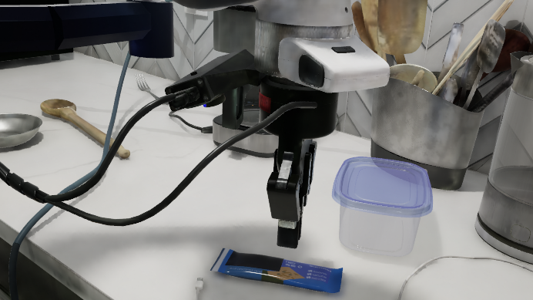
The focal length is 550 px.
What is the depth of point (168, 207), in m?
0.754
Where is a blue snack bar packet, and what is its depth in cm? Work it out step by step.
Pixel: (267, 267)
Opposite edges: (216, 260), (341, 281)
Span in the image = sqrt((341 - 216)^2 + (281 - 260)^2) = 127 px
Physical span ≈ 14.3 cm
Depth = focal length * physical span / span in the image = 550 * 14.3 / 127 = 61.9 cm
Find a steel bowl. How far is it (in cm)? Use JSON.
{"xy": [5, 123], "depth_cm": 99.1}
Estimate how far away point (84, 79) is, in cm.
137.1
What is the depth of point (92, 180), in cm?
41.1
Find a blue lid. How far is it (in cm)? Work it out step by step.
Pixel: (411, 189)
Opposite edges: (334, 179), (432, 193)
Span in the image = sqrt((432 - 334)^2 + (193 - 179)^2) = 99 px
Physical span ≈ 12.3 cm
Depth = focal length * physical span / span in the image = 550 * 12.3 / 99 = 68.3 cm
